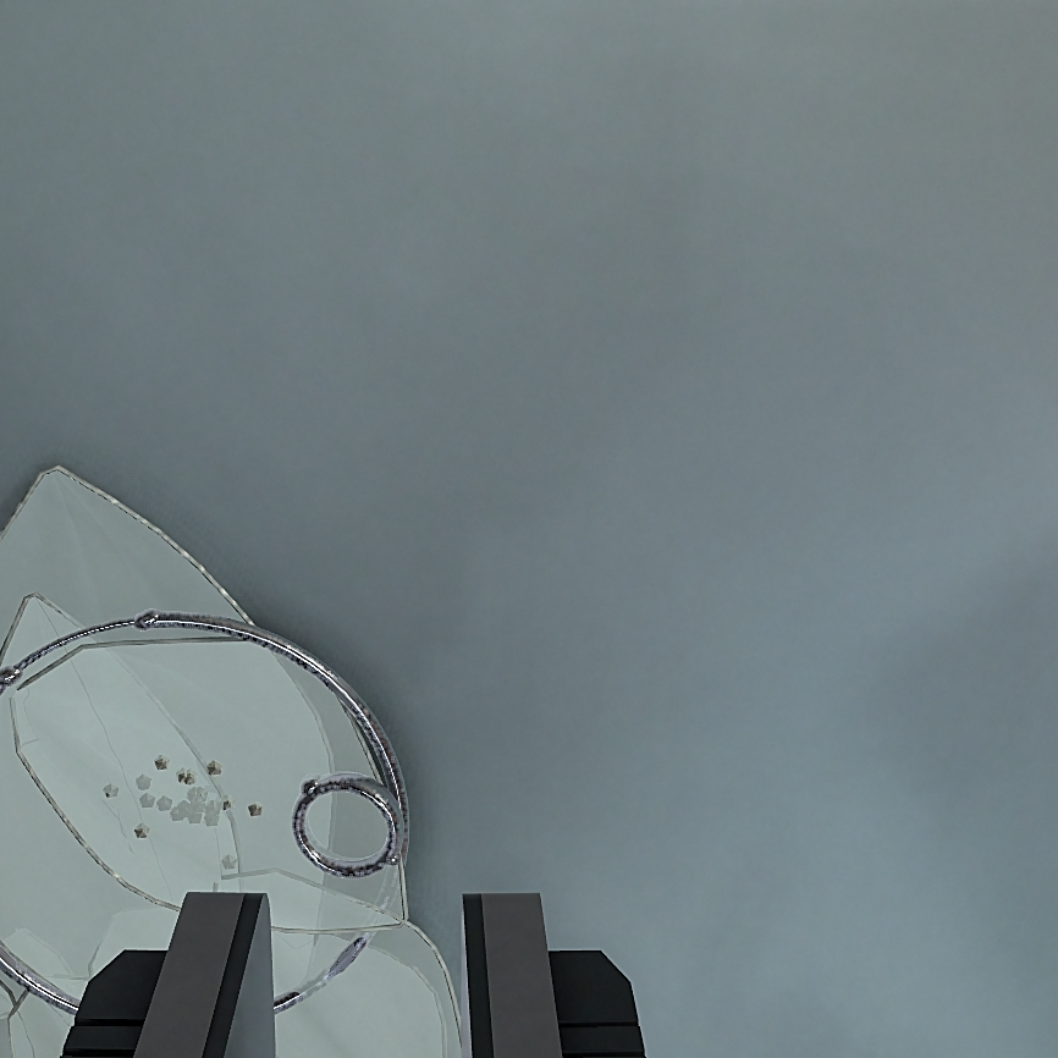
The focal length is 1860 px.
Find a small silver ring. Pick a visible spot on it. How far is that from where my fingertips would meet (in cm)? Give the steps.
Where the fingertips would meet: pixel (363, 1030), depth ≈ 15.8 cm
Small silver ring: pixel (379, 861), depth ≈ 20.1 cm
Ahead = object depth - fingertip depth = 20.1 - 15.8 = 4.3 cm
Right of the fingertips ≈ 0.0 cm
Down from the fingertips ≈ -0.8 cm
Distance = √(ahead² + right² + down²) = √(4.3² + 0.0² + (-0.8)²) = 4.4 cm
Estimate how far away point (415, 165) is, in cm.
18.3
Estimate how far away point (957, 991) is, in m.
0.21
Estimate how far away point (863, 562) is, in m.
0.20
